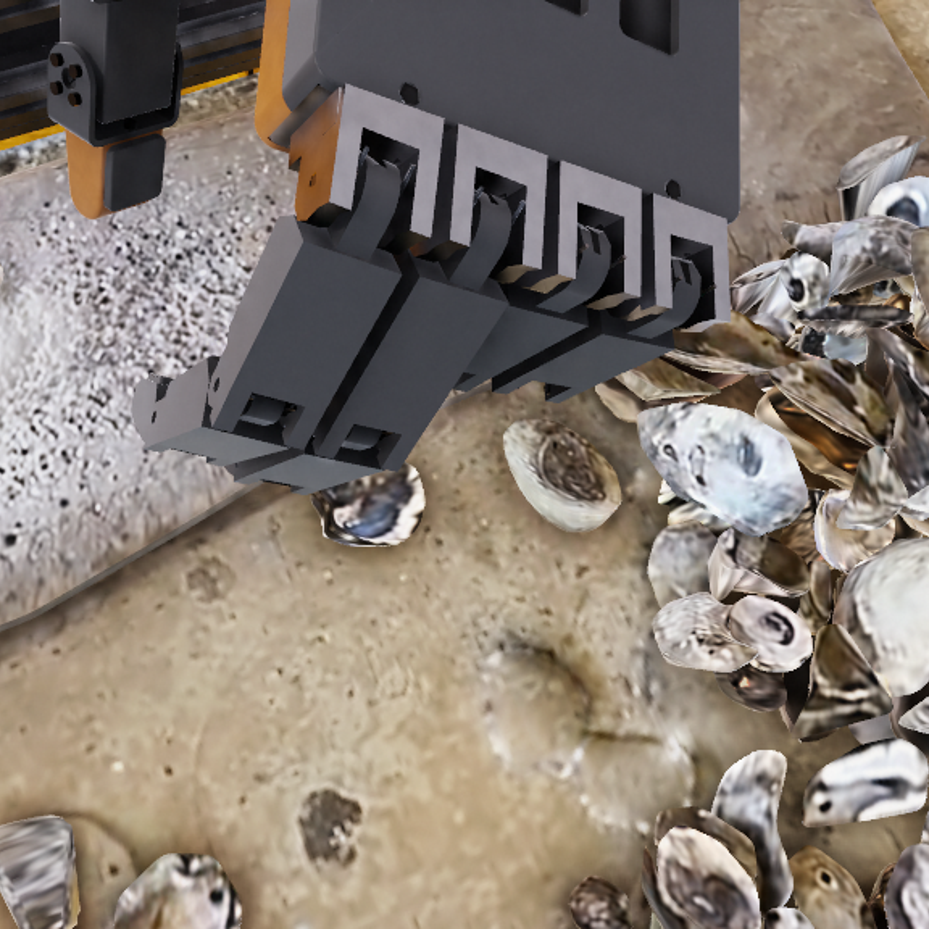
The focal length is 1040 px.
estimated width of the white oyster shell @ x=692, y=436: 4.2 centimetres.
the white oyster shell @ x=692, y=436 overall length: 7.5 centimetres.
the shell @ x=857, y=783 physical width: 2.9 centimetres.
